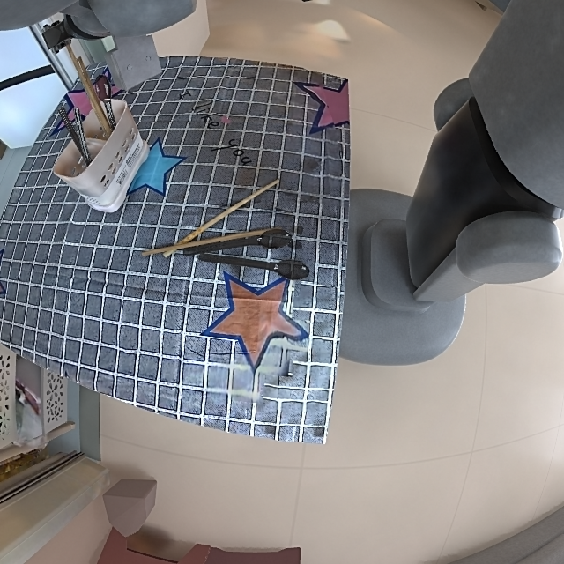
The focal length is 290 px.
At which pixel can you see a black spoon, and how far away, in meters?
(281, 240), 0.478 meters

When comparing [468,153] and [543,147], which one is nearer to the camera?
[543,147]

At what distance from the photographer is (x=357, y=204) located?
2.695ft

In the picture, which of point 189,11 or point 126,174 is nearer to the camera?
point 189,11

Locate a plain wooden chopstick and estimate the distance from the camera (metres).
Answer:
[90, 95], 0.317 metres

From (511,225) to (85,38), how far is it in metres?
0.452

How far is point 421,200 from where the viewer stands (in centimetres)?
40.1

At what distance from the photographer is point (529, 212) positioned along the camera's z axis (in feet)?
0.713

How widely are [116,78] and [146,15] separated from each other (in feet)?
0.349

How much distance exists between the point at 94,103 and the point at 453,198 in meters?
0.535

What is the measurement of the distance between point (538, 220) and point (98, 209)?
66.5cm

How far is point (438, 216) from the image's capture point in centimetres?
33.6

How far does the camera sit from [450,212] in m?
0.303

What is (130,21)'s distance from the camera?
0.107 m

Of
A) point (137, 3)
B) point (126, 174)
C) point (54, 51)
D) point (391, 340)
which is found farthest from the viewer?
point (391, 340)

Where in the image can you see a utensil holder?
[118,170]

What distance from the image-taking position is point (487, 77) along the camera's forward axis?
0.174 meters

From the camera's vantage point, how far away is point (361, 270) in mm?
765

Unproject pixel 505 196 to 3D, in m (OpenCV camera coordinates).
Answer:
(0.228, -0.087, 0.225)

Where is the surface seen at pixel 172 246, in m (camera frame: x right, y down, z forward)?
(-0.181, -0.059, 0.452)
